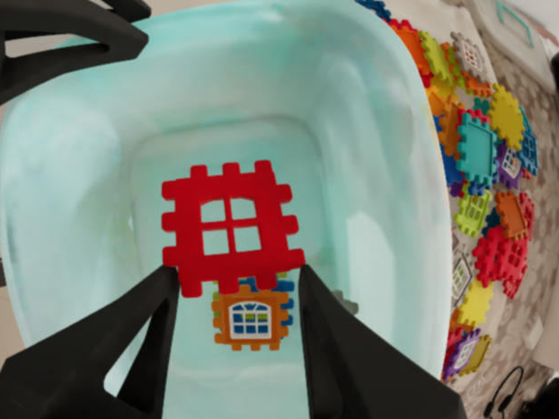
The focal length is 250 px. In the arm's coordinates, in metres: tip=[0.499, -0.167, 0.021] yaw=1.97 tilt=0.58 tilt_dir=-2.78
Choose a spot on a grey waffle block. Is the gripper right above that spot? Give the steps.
Grey waffle block: pixel (460, 257)
Where the gripper would land: (246, 243)
Error right in the picture ≈ 0.197 m
Error up in the picture ≈ -0.025 m
Picture right, in the arm's axes = (cos(yaw), sin(yaw)) = (cos(1.97), sin(1.97)) = (-0.389, 0.921)
Picture up, in the arm's axes = (-sin(yaw), cos(yaw)) = (-0.921, -0.389)
Move = error right · picture right + error up · picture up = 0.197 · (-0.389, 0.921) + (-0.025) · (-0.921, -0.389) = (-0.054, 0.191) m
Target = tip + move = (0.499, -0.167) + (-0.054, 0.191) = (0.445, 0.024) m
Distance to move = √((-0.054)² + 0.191²) = 0.198 m
Lined up (within 0.02 m)? 0.198 ≥ 0.02, so no
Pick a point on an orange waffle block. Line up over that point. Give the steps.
Orange waffle block: pixel (477, 88)
Where the gripper would land: (246, 243)
Error right in the picture ≈ 0.234 m
Error up in the picture ≈ 0.140 m
Picture right, in the arm's axes = (cos(yaw), sin(yaw)) = (cos(1.97), sin(1.97)) = (-0.389, 0.921)
Picture up, in the arm's axes = (-sin(yaw), cos(yaw)) = (-0.921, -0.389)
Move = error right · picture right + error up · picture up = 0.234 · (-0.389, 0.921) + 0.140 · (-0.921, -0.389) = (-0.220, 0.161) m
Target = tip + move = (0.499, -0.167) + (-0.220, 0.161) = (0.279, -0.006) m
Distance to move = √((-0.220)² + 0.161²) = 0.273 m
Lined up already (within 0.02 m)? 0.273 ≥ 0.02, so no
